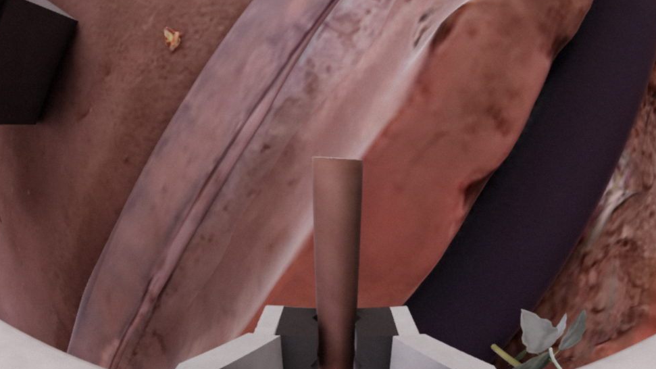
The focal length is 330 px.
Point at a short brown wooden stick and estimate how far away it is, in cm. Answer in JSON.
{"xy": [332, 248], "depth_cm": 7.1}
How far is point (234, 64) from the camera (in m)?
0.26
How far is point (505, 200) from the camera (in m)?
0.17
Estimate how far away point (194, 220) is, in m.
0.28
